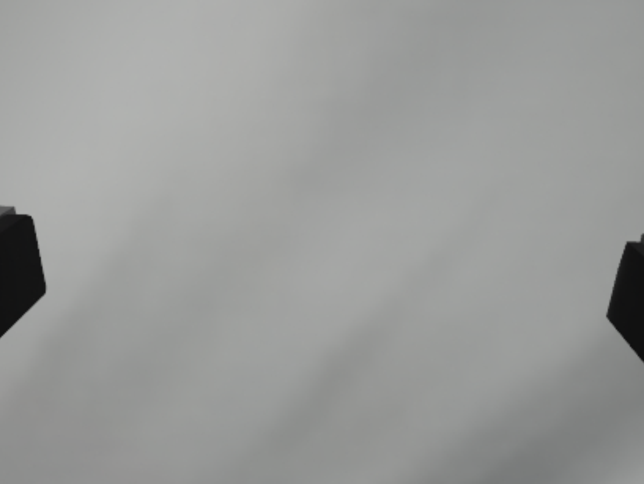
The camera sees the surface at (22, 246) at a depth of 78 millimeters.
From the lens, the surface at (8, 210) is about 80 millimeters away.
From where the picture was taken, the surface at (629, 262) is about 77 millimeters away.
The surface at (25, 279) and the surface at (8, 210) sit about 10 millimeters from each other.
In this image, the depth of the surface at (7, 282) is roughly 75 millimeters.
Seen from the camera, the surface at (2, 219) lies at a depth of 78 millimeters.
